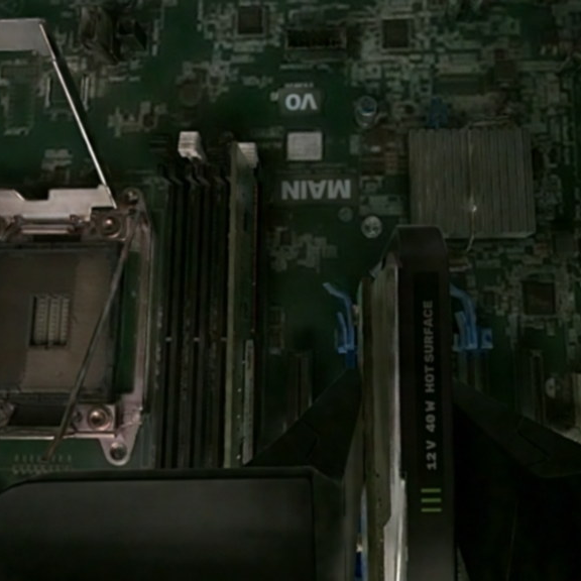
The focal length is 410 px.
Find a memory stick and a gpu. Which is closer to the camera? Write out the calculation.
Memory stick: at (234, 459), depth ≈ 12.2 cm
Gpu: at (424, 502), depth ≈ 7.3 cm
Depths: 7.3 < 12.2
Closer: gpu
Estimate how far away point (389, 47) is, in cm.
16.5
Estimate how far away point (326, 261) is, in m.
0.157
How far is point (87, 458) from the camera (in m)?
0.151
